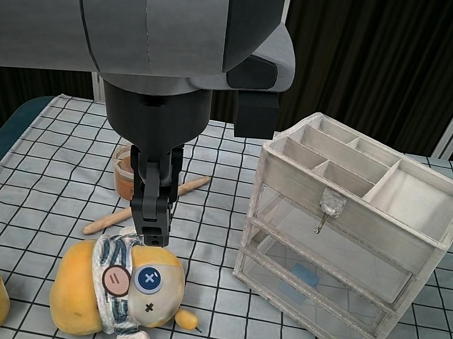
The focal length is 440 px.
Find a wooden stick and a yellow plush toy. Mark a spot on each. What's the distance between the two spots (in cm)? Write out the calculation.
Wooden stick: at (94, 228), depth ≈ 66.8 cm
Yellow plush toy: at (121, 267), depth ≈ 51.8 cm
Offset in the image plane ≈ 8.1 cm
Depth offset = 66.8 − 51.8 = 15.0 cm
Distance = √(offset in the image plane² + depth offset²) = √(8.1² + 15.0²) = 17.0 cm
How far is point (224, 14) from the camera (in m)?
0.14
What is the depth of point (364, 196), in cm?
45.0
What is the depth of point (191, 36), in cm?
14.1
